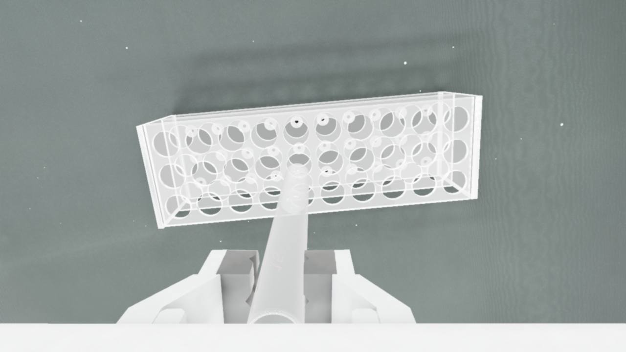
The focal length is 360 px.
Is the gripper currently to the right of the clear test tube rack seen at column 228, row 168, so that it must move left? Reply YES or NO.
YES
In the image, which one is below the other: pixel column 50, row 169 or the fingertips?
The fingertips appear below pixel column 50, row 169 in the image.
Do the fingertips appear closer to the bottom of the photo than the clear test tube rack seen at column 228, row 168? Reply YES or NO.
YES.
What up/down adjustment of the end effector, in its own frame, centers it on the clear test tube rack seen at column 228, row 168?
It's 0.7 in down in the gripper's frame.
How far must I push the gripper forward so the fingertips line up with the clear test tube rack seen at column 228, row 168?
It's 7.5 in.
